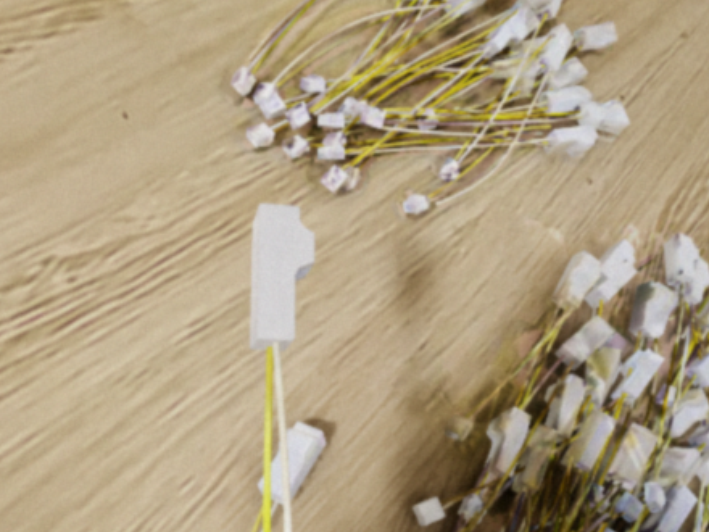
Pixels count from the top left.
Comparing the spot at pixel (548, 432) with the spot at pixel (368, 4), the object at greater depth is the spot at pixel (368, 4).
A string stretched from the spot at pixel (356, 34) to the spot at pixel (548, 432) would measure nineteen centimetres.
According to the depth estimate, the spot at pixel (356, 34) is thirty-two centimetres from the camera.
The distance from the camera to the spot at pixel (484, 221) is thirty centimetres.
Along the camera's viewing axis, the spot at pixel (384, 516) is twenty-two centimetres out.
